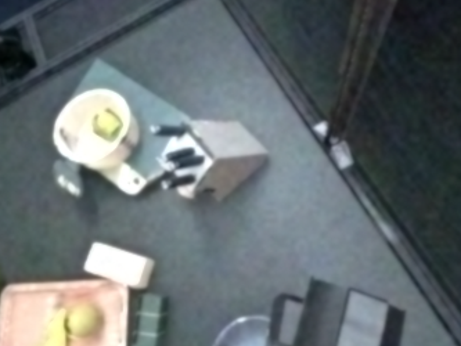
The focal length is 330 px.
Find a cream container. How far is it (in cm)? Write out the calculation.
Position in the image: (107, 157)
Edges: (54, 167), (127, 105)
Size in the image = √((127 - 54)² + (167 - 105)²) = 96 px
True size ≈ 14.8 cm
Distance from the camera = focal length · true size / size in the image = 330 · 14.8 / 96 = 50.9 cm
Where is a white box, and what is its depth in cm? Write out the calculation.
Position in the image: (97, 262)
Edges: (90, 255), (149, 275)
Size in the image = √((149 - 90)² + (275 - 255)²) = 62 px
True size ≈ 9.4 cm
Distance from the camera = focal length · true size / size in the image = 330 · 9.4 / 62 = 50.0 cm
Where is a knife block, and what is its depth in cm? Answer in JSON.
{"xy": [234, 166], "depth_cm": 45.2}
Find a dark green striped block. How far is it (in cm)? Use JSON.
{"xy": [150, 324], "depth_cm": 44.6}
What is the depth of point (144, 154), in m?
0.536
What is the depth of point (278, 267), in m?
0.470
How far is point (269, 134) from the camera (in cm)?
53.9
